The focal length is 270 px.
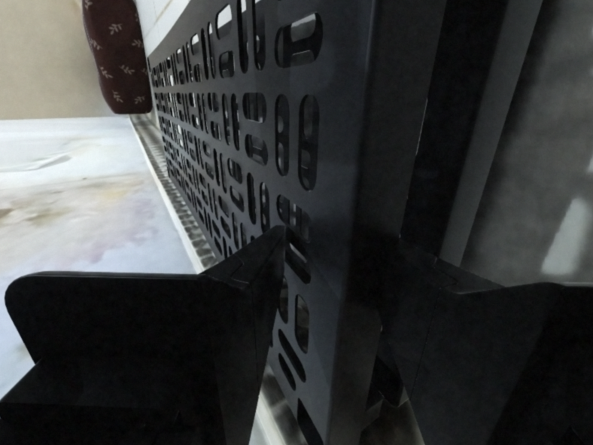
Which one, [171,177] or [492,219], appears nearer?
[492,219]

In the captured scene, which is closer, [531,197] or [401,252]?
[401,252]

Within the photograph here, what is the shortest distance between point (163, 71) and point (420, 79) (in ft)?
1.264

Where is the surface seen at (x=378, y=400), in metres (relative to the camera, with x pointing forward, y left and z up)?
(0.139, -0.041, -0.089)

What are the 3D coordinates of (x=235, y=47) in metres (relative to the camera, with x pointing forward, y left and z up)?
(0.119, 0.029, 0.081)

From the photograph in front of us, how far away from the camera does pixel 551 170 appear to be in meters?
0.102

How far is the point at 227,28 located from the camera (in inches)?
9.46

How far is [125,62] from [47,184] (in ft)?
2.624

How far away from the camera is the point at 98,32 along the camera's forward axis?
96.4 centimetres

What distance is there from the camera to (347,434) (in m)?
0.124

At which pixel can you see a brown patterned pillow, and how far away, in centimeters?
[117,75], 106.8 centimeters

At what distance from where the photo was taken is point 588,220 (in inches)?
3.85

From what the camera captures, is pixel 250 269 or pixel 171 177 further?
pixel 171 177

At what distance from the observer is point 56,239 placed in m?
0.352

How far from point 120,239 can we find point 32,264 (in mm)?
90

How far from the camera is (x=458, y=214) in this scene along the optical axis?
0.103m

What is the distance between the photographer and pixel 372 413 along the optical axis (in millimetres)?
141

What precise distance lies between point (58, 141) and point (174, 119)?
97.6 centimetres
